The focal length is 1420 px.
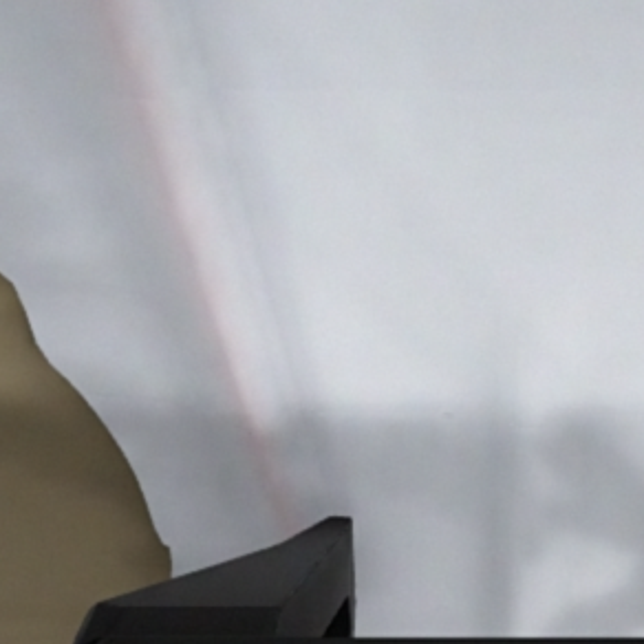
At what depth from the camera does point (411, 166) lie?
0.548 feet

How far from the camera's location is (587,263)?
0.174 m

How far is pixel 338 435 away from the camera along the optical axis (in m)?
0.195

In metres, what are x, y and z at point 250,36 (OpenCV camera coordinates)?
(-0.008, -0.032, 0.158)

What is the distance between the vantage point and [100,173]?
6.74 inches

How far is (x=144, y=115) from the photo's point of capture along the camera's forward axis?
16.2cm

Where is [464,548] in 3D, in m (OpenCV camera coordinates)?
(0.021, 0.033, 0.208)

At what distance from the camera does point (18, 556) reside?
0.222 m

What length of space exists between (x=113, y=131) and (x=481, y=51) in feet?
0.143

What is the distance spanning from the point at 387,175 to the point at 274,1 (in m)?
0.026

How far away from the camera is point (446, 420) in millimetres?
192

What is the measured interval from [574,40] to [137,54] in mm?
48

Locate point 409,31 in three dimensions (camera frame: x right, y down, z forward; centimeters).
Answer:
(1.0, -3.2, 15.6)

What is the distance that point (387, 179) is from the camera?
168 mm

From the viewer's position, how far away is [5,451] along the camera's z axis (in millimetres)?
208
